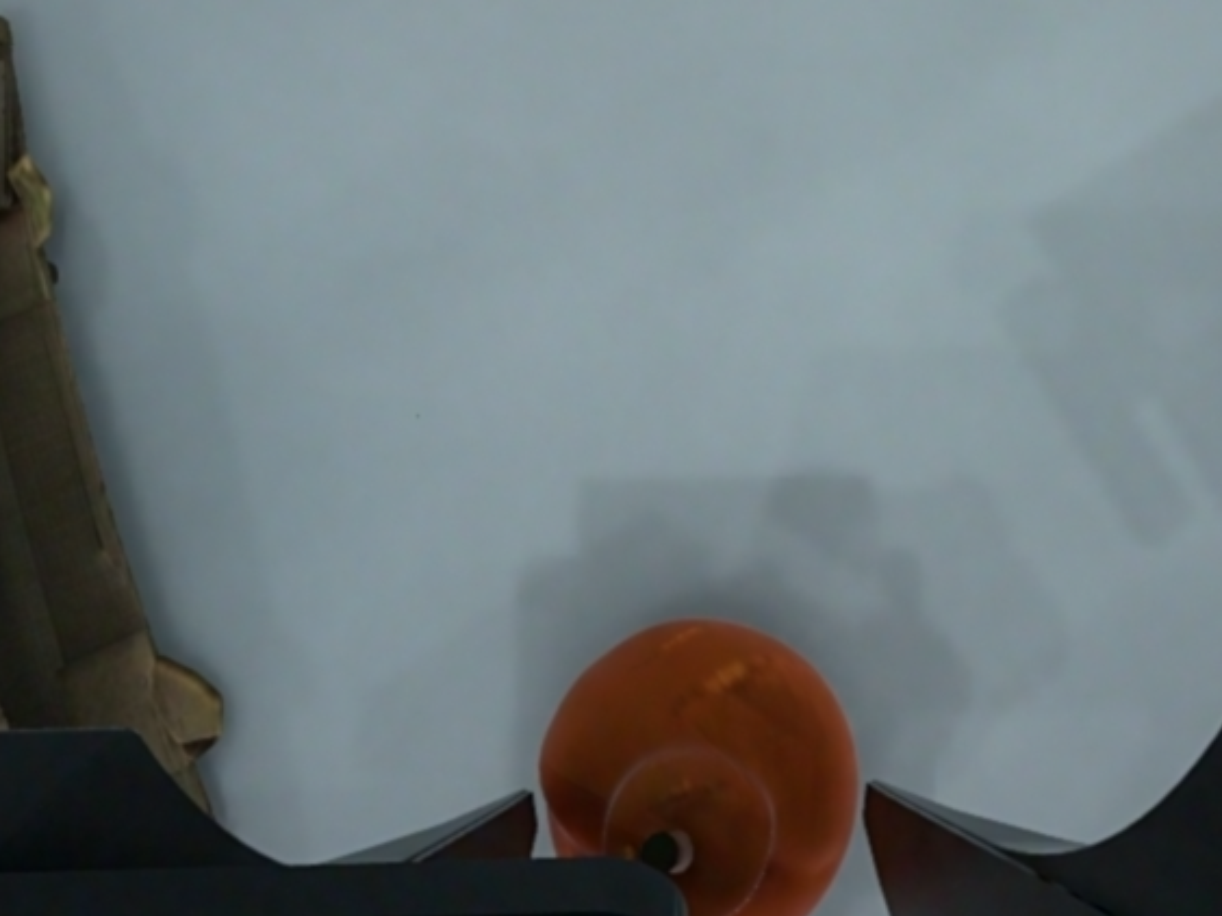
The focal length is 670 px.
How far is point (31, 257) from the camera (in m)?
0.225
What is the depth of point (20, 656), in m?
0.204
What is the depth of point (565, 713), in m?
0.166
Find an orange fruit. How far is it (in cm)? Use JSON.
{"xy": [730, 730], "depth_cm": 15.0}
